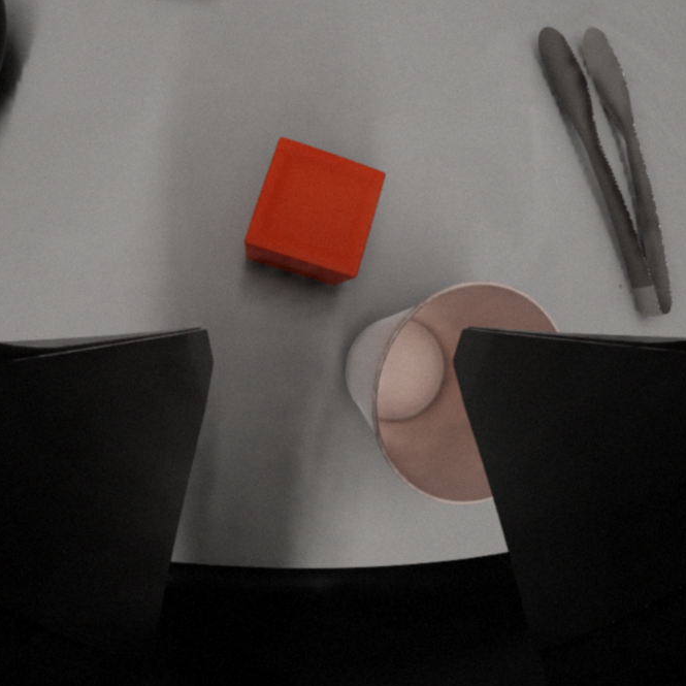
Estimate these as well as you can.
Of the point at <639, 246> and the orange-red block @ <298, 216>, the camera is farther from the point at <639, 246>.
The distance from the camera to the point at <448, 510> comes out to 289 millimeters.
The camera is separated from the point at <35, 496> by 36 millimeters.
Looking through the camera, the point at <567, 149> is about 297 millimeters away.
The distance from the camera to the point at <539, 234> is 293 millimeters.
The distance between the lens and the point at <328, 563> is 276 millimeters.
